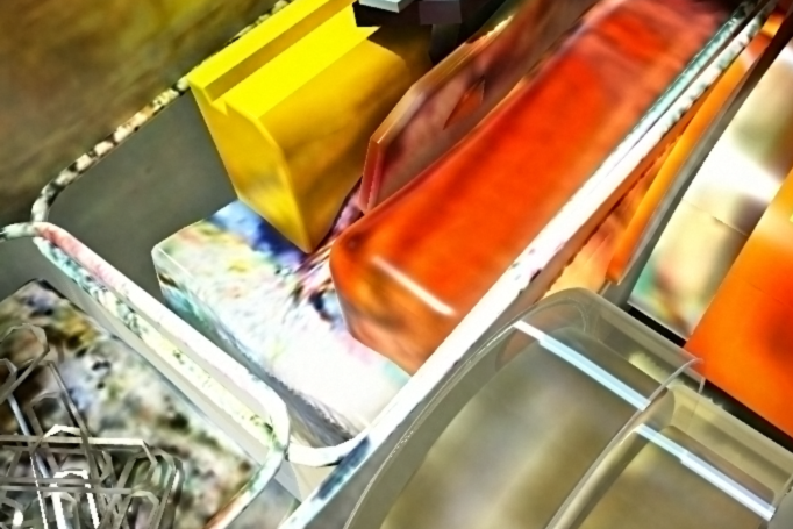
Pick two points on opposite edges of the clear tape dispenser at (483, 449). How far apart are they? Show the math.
Actual span ≈ 2.1 cm
Endpoints: (431, 401), (561, 522)
Span in the image = sqrt((561 - 431)^2 + (522 - 401)^2) = 178 px
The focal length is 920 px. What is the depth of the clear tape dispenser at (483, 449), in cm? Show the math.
Distance from the camera = focal length * actual span / span in the image = 920 * 2.1 / 178 = 10.9 cm
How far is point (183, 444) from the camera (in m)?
0.141
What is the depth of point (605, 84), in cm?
16.0
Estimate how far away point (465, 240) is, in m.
0.147
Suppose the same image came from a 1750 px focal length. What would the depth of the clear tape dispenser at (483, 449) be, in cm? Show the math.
Distance from the camera = focal length * actual span / span in the image = 1750 * 2.1 / 178 = 20.6 cm
